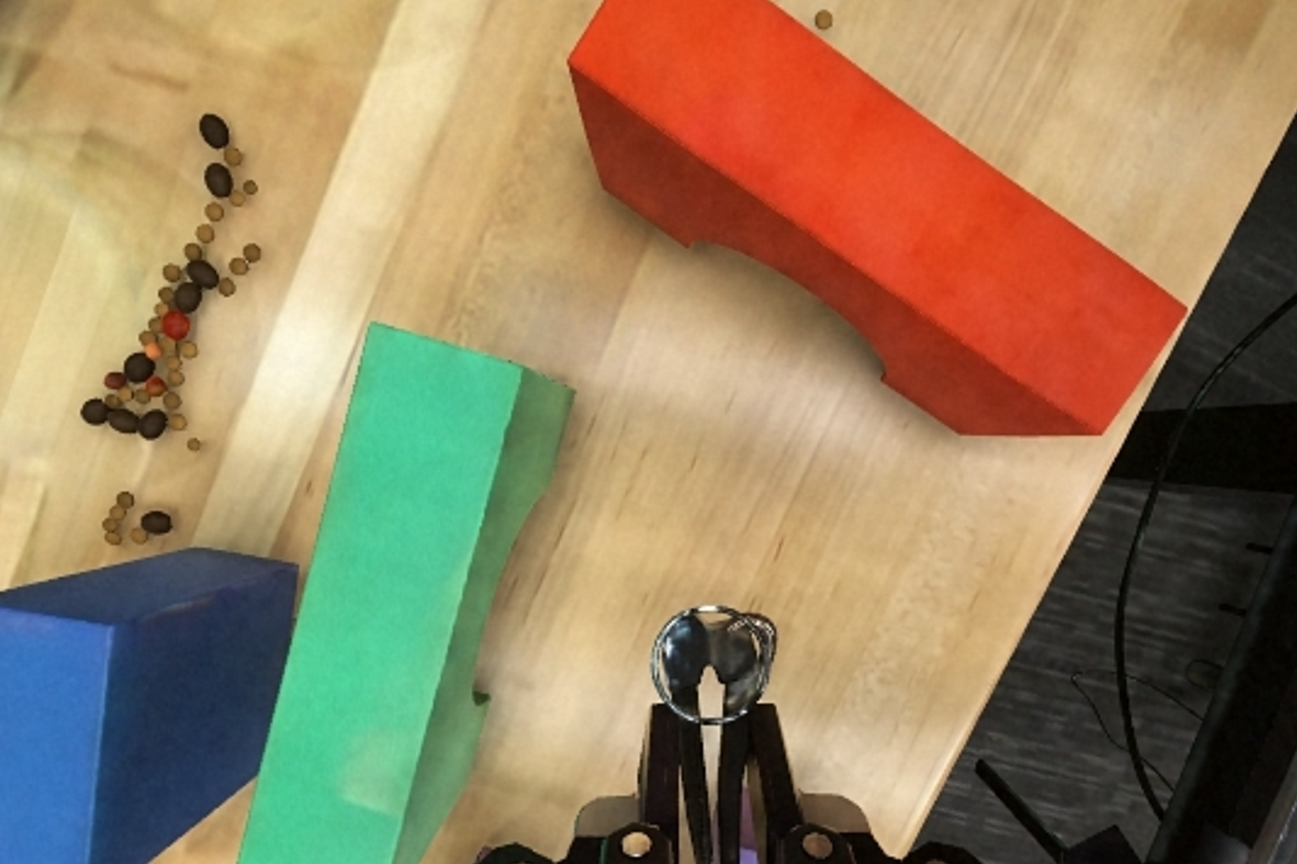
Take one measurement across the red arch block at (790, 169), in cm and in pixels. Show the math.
True span ≈ 14.8 cm
Edges: (589, 23), (1119, 408)
Span in the image = √((1119 - 589)² + (408 - 23)²) = 655 px
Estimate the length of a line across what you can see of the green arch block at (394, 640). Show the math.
True span ≈ 4.8 cm
Edges: (296, 616), (476, 661)
Span in the image = √((476 - 296)² + (661 - 616)²) = 186 px
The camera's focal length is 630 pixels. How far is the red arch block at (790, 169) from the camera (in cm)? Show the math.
Depth = focal length · true span / span in the image = 630 · 14.8 / 655 = 14.2 cm
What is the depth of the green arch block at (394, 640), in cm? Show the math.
Depth = focal length · true span / span in the image = 630 · 4.8 / 186 = 16.3 cm
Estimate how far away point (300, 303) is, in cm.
21.4
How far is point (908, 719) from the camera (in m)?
0.234
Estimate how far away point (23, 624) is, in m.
0.148
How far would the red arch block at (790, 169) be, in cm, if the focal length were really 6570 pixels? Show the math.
Depth = focal length · true span / span in the image = 6570 · 14.8 / 655 = 148.5 cm
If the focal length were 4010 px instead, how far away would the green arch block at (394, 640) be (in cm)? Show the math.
Depth = focal length · true span / span in the image = 4010 · 4.8 / 186 = 103.5 cm
